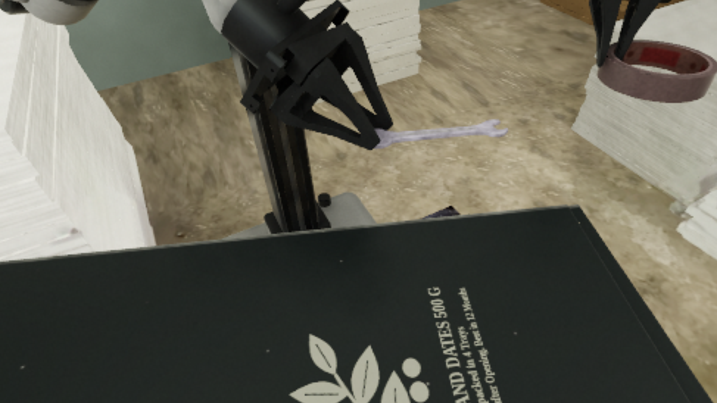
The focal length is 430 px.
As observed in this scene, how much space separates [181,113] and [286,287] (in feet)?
6.633

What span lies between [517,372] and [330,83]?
0.227 metres

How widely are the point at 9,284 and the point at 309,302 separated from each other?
0.760 ft

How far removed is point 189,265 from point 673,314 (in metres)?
1.416

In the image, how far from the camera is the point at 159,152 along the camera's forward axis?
1.893 meters

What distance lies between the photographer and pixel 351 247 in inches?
13.32

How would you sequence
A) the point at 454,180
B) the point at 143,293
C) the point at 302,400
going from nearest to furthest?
the point at 302,400
the point at 143,293
the point at 454,180

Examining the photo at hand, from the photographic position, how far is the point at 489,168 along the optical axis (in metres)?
1.727

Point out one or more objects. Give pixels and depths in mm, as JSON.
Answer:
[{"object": "silver wrench", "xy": [392, 138], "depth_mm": 357}, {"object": "dark cardboard sheet", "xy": [669, 350], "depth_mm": 272}, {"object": "tape roll", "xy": [682, 83], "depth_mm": 376}]

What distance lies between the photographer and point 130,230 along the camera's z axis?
1.264 meters

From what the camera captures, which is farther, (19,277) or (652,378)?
(19,277)

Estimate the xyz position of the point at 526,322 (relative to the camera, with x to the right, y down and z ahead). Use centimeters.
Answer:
(11.2, 8.1, 28.7)

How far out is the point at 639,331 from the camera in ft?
0.918

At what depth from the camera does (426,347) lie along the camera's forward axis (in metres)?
0.278

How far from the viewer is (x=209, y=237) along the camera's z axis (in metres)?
1.531

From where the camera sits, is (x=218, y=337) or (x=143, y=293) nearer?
(x=218, y=337)

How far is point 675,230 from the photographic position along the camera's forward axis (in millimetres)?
1467

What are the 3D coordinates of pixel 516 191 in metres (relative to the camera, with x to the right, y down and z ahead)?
(0.594, -0.037, 1.627)
